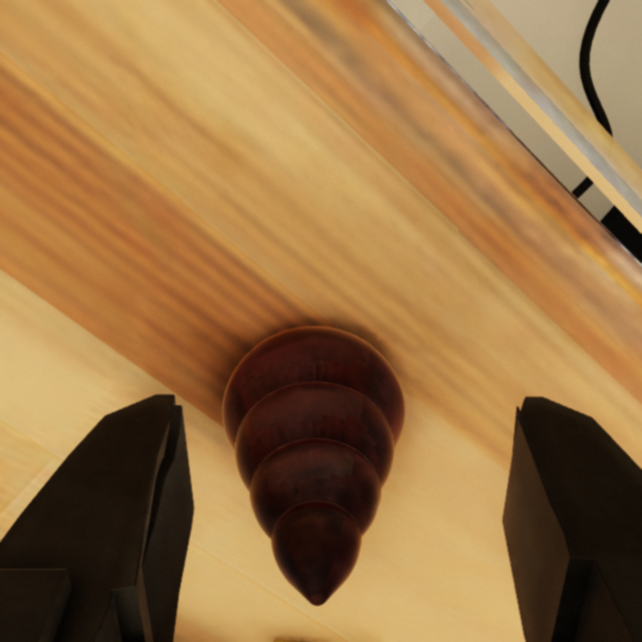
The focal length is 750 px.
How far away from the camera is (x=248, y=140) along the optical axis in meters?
0.125

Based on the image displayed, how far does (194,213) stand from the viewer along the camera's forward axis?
131mm

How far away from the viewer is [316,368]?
129mm

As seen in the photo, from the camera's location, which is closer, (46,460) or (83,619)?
(83,619)

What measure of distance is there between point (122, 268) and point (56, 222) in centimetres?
1.4

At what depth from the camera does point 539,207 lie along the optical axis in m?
0.131

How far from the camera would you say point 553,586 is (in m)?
0.090

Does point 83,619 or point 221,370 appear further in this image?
point 221,370

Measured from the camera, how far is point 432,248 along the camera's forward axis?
13.5 centimetres

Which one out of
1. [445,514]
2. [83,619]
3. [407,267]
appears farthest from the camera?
[445,514]

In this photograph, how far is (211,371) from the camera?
0.146 m

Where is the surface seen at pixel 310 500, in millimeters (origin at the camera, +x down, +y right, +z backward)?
(27, -2, -112)

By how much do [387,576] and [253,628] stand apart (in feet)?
0.117

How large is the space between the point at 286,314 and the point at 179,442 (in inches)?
1.59

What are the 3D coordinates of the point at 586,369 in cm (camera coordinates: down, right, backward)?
(1.0, 5.2, -14.7)

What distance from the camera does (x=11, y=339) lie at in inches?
5.58

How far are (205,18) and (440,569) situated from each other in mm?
126

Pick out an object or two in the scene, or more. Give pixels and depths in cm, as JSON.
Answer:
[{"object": "brown toy tree", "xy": [325, 401], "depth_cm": 12.2}]
